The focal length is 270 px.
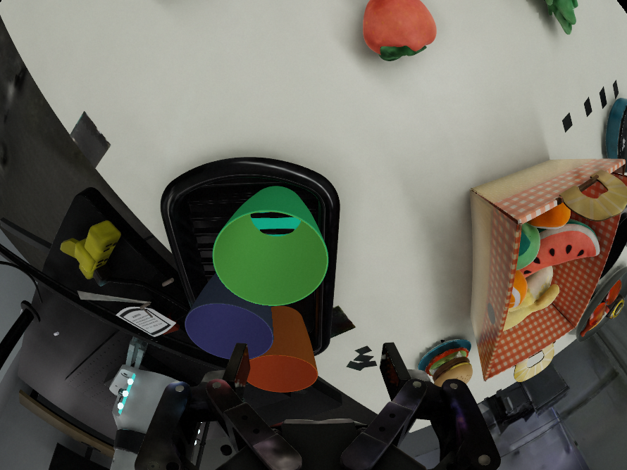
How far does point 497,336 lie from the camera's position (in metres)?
0.219

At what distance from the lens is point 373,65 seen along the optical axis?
0.185 m

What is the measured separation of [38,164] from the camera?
82.9cm

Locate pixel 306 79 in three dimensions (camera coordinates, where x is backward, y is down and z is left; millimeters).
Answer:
(-189, -123, 5)

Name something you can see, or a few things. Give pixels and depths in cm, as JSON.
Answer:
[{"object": "light red toy", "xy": [391, 21], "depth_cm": 13.1}, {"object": "green cup", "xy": [289, 264], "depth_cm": 22.4}, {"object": "red gingham basket", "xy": [573, 184], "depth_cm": 14.7}]

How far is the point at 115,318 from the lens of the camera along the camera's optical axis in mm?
306

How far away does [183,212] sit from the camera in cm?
22.4

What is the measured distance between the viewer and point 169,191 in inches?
7.72

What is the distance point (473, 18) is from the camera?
15.7 cm

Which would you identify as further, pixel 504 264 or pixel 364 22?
pixel 504 264

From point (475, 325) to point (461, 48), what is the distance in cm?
33.3

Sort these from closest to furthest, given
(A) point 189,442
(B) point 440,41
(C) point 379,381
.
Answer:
(A) point 189,442, (B) point 440,41, (C) point 379,381

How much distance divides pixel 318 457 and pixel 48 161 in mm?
1578

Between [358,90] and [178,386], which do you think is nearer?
[178,386]

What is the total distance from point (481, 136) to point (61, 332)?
0.749m

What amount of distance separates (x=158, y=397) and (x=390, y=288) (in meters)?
0.376

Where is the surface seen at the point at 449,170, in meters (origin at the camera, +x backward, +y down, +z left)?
(-0.233, -0.063, -0.131)

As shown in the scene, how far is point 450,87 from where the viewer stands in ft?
0.633
